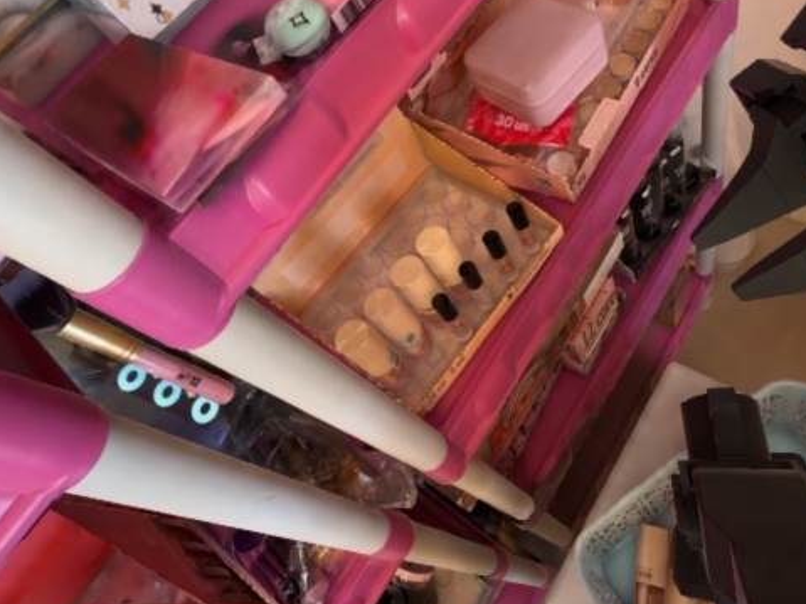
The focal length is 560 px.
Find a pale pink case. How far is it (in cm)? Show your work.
Location: (544, 32)
Edges: (493, 104), (582, 8)
Apparent span = √((582 − 493)² + (104 − 8)²) = 131 px
Real span ≈ 11.5 cm
Distance from the camera = focal length × real span / apparent span = 560 × 11.5 / 131 = 49.2 cm
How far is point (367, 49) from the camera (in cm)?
24.2
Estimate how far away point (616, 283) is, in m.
0.793
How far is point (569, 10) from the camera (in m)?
0.509
